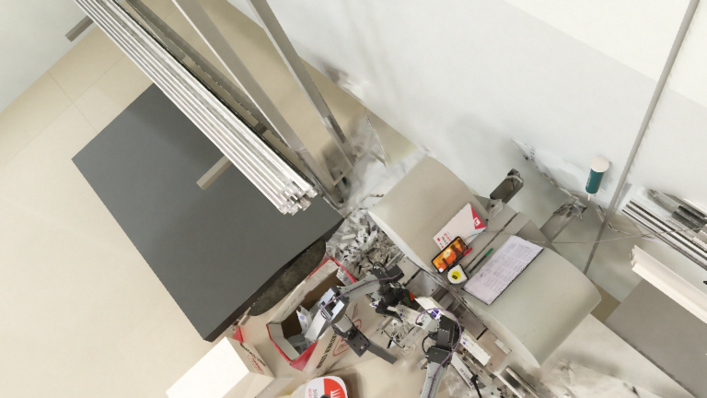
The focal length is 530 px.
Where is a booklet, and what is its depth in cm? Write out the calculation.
Pixel: (469, 227)
Opposite edges: (441, 249), (477, 214)
Size in pixels = √((477 - 441)² + (249 - 214)²) = 50 px
Real size ≈ 21.1 cm
Depth = focal length × real size / size in pixels = 530 × 21.1 / 50 = 223.7 cm
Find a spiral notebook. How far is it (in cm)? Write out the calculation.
Pixel: (509, 269)
Opposite edges: (475, 297), (528, 241)
Size in pixels = √((528 - 475)² + (297 - 241)²) = 77 px
Real size ≈ 30.5 cm
Depth = focal length × real size / size in pixels = 530 × 30.5 / 77 = 209.9 cm
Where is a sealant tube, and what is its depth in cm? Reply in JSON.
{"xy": [596, 179], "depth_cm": 198.9}
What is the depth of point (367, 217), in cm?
351.4
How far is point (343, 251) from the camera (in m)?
3.505
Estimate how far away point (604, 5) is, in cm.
136.4
